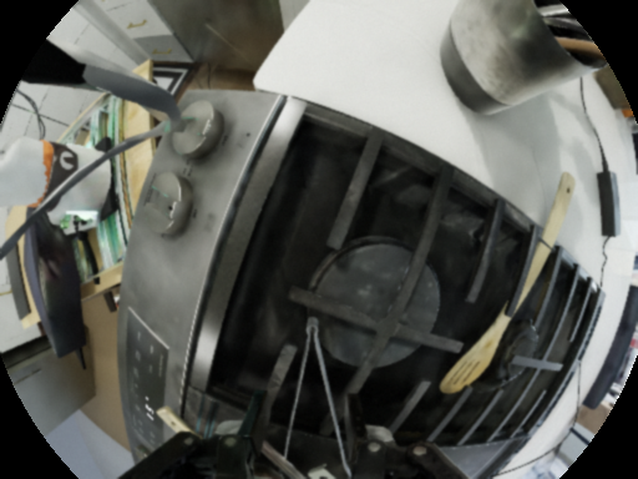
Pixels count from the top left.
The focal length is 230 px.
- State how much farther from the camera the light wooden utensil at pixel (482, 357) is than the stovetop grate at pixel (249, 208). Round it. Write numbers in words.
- six centimetres
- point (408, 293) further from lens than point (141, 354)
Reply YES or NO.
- NO
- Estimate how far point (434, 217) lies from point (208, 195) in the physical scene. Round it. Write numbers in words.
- seventeen centimetres
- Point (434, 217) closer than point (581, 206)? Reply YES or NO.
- YES
